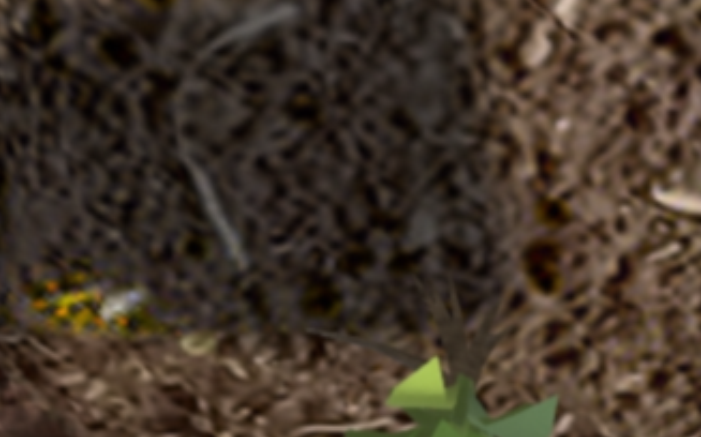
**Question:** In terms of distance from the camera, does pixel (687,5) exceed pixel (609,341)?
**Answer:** no

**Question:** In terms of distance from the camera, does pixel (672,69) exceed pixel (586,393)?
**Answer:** no

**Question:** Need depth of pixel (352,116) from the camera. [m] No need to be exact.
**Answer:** 0.17 metres from the camera.

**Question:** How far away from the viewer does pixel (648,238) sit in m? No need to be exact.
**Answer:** The depth is 0.17 metres.

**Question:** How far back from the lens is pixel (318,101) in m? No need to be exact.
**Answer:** I'd say 0.17 metres.

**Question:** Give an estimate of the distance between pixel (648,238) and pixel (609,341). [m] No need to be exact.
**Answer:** 0.02 metres or so.

